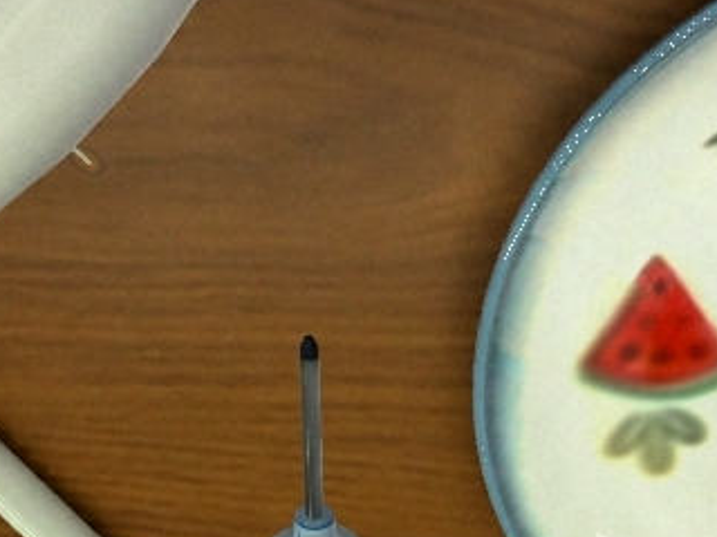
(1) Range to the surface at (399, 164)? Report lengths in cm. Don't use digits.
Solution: twenty-seven centimetres
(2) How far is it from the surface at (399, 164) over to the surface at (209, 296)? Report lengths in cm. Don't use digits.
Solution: six centimetres
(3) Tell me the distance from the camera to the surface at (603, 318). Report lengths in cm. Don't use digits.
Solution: twenty-seven centimetres
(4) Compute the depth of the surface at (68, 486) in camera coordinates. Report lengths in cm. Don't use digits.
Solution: thirty-one centimetres
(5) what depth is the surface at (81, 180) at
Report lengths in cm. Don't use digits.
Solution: twenty-seven centimetres
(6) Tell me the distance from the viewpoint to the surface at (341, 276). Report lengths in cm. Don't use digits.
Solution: twenty-eight centimetres
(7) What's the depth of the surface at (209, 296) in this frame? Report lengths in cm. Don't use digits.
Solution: twenty-eight centimetres
